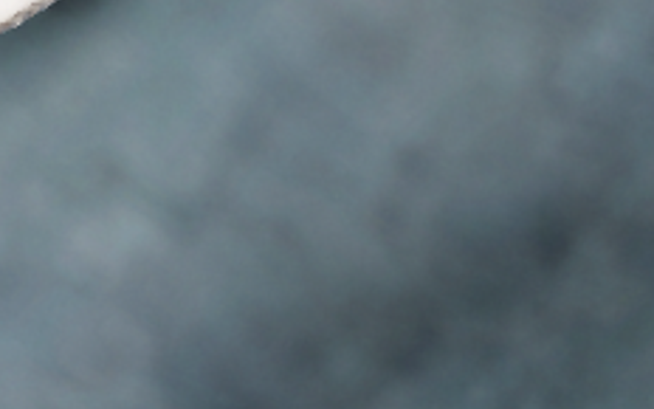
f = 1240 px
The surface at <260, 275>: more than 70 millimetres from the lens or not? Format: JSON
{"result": true}
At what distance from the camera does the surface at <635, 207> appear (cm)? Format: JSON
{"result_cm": 14.1}
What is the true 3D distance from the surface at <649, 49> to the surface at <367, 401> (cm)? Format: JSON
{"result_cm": 5.7}
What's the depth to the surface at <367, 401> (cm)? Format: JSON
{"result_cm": 15.7}
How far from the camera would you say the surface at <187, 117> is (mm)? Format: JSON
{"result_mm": 142}
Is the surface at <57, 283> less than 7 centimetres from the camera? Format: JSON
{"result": false}
